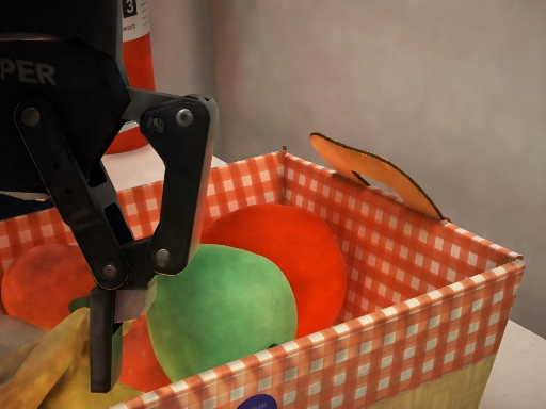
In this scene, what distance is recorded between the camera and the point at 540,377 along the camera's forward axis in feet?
1.72

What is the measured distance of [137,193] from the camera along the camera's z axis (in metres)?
0.52

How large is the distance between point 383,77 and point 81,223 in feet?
1.39

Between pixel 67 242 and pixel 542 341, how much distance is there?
0.809 ft

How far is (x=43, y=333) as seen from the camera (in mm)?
436

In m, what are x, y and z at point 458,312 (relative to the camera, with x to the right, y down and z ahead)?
(0.070, 0.041, 0.406)

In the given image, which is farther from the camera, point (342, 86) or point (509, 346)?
point (342, 86)

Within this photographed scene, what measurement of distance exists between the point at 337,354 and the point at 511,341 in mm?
206

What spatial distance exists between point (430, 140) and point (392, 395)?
336 mm

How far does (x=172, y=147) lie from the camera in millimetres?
351

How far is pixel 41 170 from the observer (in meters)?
0.35

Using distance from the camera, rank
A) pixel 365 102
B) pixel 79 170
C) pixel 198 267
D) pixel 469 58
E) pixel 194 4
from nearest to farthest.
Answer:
pixel 79 170
pixel 198 267
pixel 469 58
pixel 365 102
pixel 194 4

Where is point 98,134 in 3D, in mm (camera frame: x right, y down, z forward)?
(-58, -23, 357)

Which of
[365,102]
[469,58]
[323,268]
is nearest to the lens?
[323,268]

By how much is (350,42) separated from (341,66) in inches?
0.94

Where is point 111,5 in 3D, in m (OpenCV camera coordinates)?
(-0.053, -0.065, 0.351)

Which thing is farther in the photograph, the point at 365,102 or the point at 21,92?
the point at 365,102

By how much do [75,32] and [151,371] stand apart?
0.18m

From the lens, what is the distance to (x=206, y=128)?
0.35m

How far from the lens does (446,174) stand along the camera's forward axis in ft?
2.34

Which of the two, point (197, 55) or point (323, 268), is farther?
point (197, 55)

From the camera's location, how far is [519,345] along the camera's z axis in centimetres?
55.3

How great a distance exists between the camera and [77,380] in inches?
16.01
